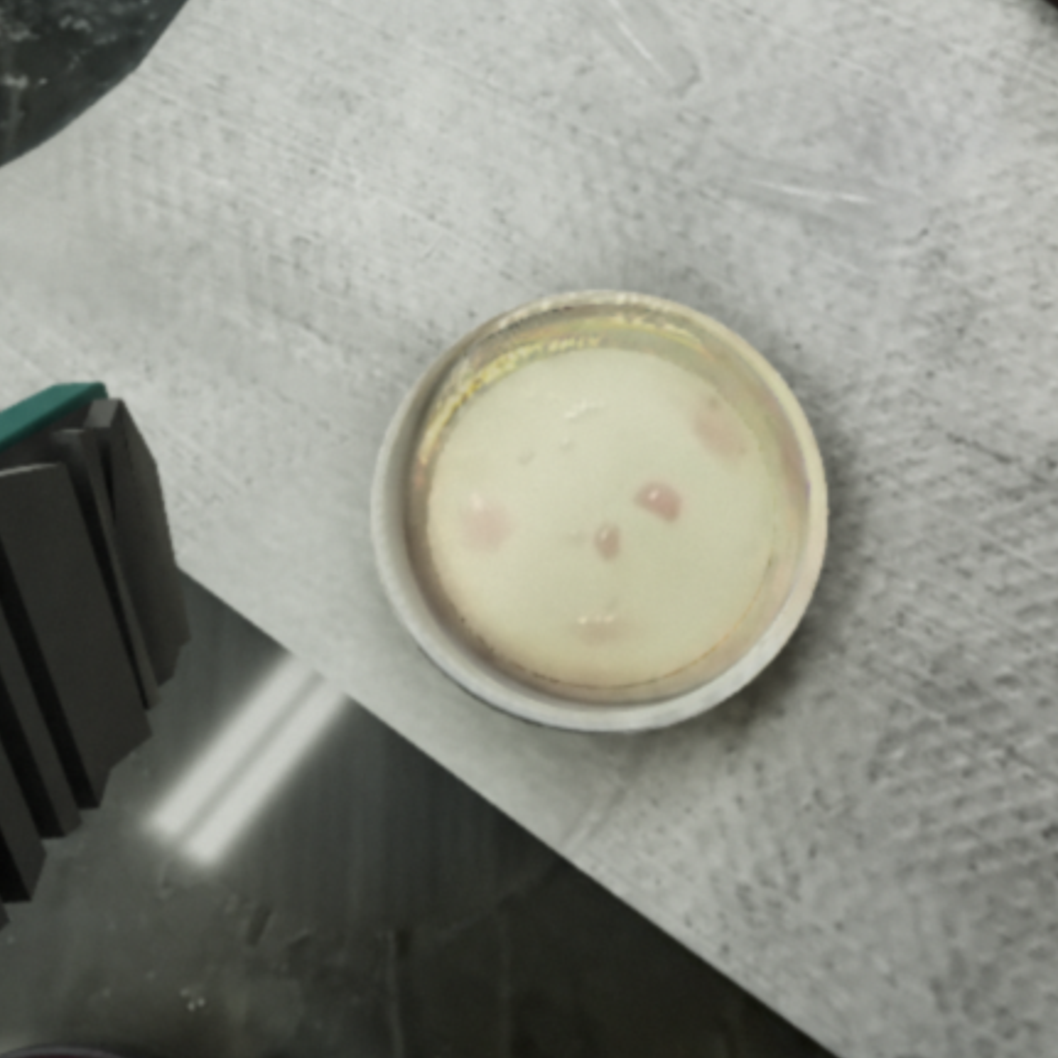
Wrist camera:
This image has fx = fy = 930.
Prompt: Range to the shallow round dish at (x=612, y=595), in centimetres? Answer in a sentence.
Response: The distance from the camera to the shallow round dish at (x=612, y=595) is 13.2 centimetres.

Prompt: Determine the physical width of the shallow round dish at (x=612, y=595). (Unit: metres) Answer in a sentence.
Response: A grasp on the shallow round dish at (x=612, y=595) requires a jaw opening of about 0.063 metres.

